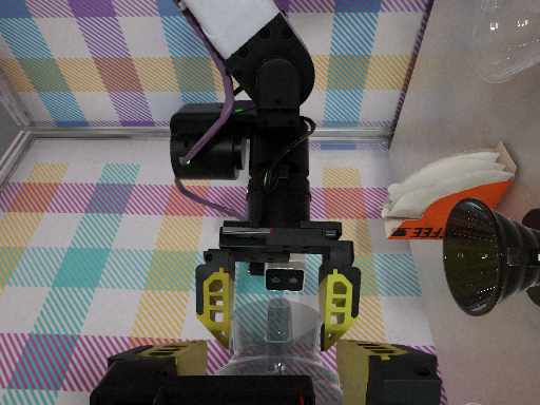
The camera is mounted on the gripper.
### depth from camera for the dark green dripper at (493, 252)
About 365 millimetres.

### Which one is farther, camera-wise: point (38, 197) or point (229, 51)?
Point (38, 197).

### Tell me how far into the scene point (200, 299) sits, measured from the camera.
About 288 millimetres.

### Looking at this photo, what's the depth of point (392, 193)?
About 487 millimetres.

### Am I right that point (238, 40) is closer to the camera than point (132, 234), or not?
Yes.

